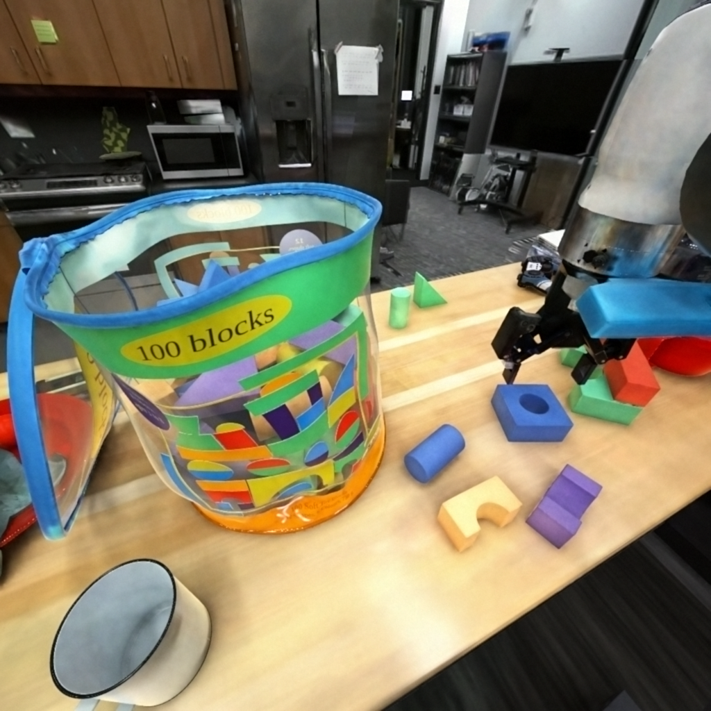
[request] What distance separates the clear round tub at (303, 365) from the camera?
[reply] Roughly 8.8 inches.
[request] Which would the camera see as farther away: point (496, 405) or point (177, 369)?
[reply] Point (496, 405).
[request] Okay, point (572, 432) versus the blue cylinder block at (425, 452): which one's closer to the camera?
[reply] The blue cylinder block at (425, 452).
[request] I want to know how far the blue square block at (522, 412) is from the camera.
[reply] Roughly 17.0 inches.
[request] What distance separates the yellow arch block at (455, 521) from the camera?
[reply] Roughly 12.7 inches.
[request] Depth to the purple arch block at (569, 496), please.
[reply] Roughly 14.1 inches.
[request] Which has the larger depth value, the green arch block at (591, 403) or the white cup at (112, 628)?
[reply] The green arch block.
